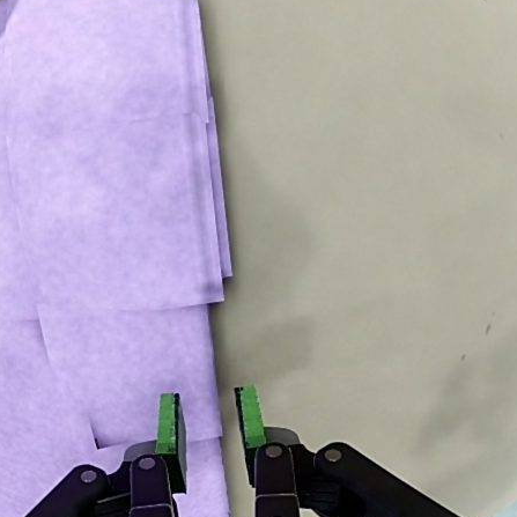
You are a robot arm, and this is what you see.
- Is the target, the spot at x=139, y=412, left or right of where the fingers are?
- left
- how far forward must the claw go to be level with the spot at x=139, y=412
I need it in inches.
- 0.4in
